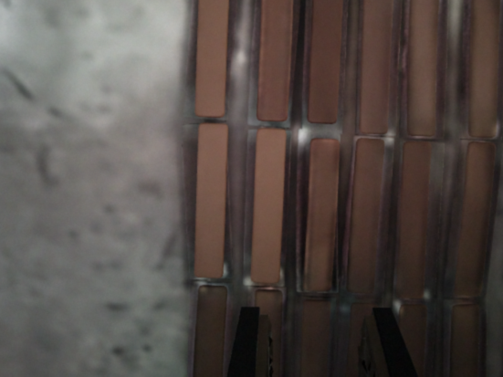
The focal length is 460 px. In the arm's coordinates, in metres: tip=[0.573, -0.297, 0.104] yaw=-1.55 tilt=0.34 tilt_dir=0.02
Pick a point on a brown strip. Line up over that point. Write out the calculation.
Brown strip: pixel (280, 68)
Going straight down, the gripper lands at: (301, 250)
Error right in the image ≈ -0.009 m
Error up in the image ≈ 0.076 m
Image right, in the arm's axes = (cos(yaw), sin(yaw)) = (cos(-1.55), sin(-1.55)) = (0.021, -1.000)
Image up, in the arm's axes = (-sin(yaw), cos(yaw)) = (1.000, 0.021)
Move = error right × image right + error up × image up = -0.009 × (0.021, -1.000) + 0.076 × (1.000, 0.021) = (0.076, 0.011) m
New position = tip + move = (0.573, -0.297) + (0.076, 0.011) = (0.649, -0.286) m
Length of the move = √(0.076² + 0.011²) = 0.077 m
Lined up already (within 0.02 m)? 0.077 ≥ 0.02, so no
